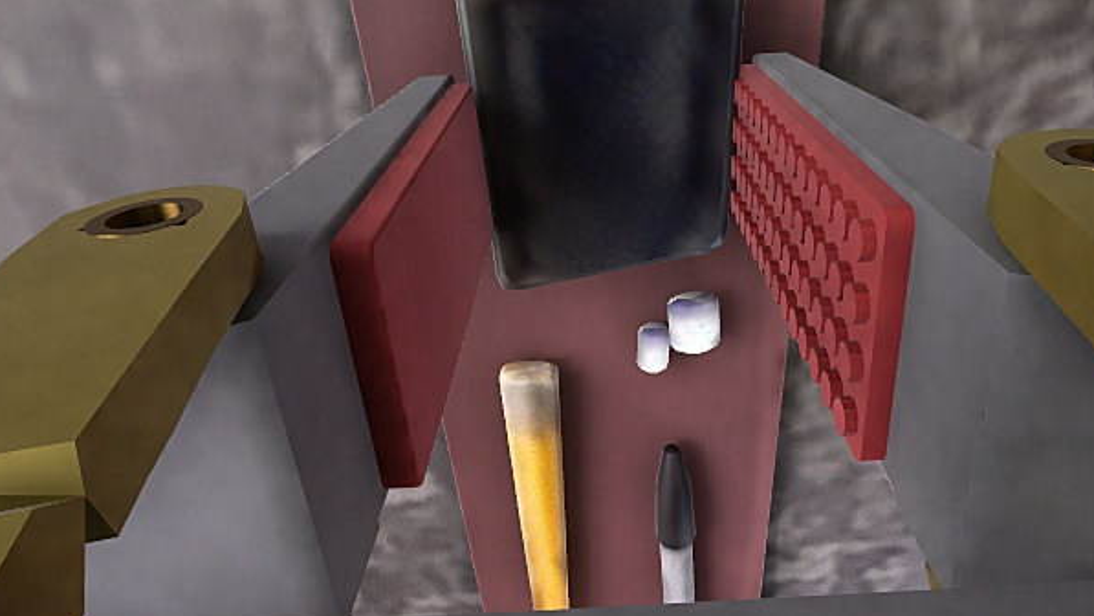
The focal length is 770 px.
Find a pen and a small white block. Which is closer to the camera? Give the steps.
Pen: pixel (673, 497), depth ≈ 15.8 cm
Small white block: pixel (693, 332), depth ≈ 13.7 cm
Depths: 13.7 < 15.8
Closer to the camera: small white block
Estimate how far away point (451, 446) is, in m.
0.159
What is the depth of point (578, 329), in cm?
14.4
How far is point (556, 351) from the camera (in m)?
0.146
